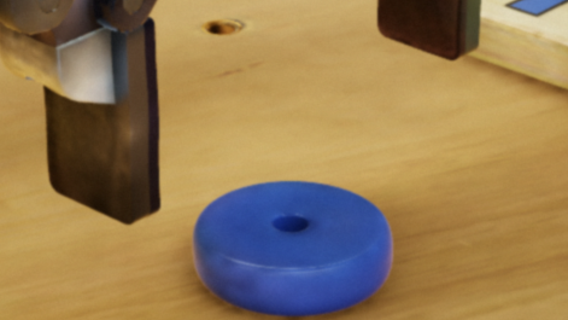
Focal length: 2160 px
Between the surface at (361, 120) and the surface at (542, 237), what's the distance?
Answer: 0.064 meters.
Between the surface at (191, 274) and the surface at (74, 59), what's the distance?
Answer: 0.075 meters.
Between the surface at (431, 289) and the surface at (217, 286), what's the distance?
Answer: 0.042 meters.
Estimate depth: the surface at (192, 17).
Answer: 0.530 meters.
